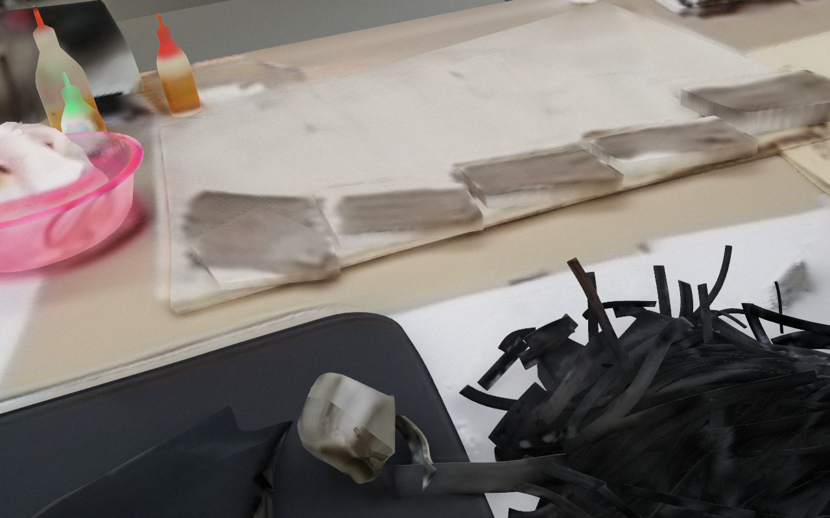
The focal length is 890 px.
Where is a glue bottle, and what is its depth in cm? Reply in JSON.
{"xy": [185, 82], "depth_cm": 138.3}
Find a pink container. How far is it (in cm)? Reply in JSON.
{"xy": [43, 230], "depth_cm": 100.1}
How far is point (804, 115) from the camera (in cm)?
105.0
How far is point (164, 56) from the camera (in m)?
1.362
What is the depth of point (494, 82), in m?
1.329
